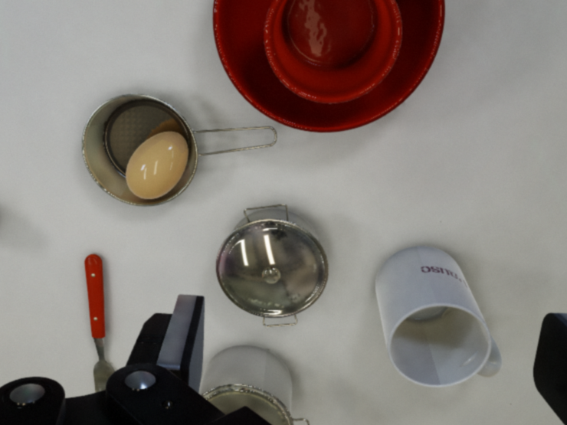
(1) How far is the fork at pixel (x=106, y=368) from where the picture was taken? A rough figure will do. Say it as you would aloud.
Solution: sixty-two centimetres
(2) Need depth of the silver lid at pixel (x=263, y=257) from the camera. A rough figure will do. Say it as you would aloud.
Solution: fifty-one centimetres
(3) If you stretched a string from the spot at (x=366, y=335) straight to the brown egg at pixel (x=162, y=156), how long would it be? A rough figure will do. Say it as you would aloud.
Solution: twenty-seven centimetres
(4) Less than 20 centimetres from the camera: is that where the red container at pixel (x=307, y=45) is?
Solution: no
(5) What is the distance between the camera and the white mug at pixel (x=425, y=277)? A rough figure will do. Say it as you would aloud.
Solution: fifty centimetres
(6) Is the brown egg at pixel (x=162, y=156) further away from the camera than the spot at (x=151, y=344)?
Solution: yes
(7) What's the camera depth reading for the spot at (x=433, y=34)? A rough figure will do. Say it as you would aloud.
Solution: forty-three centimetres
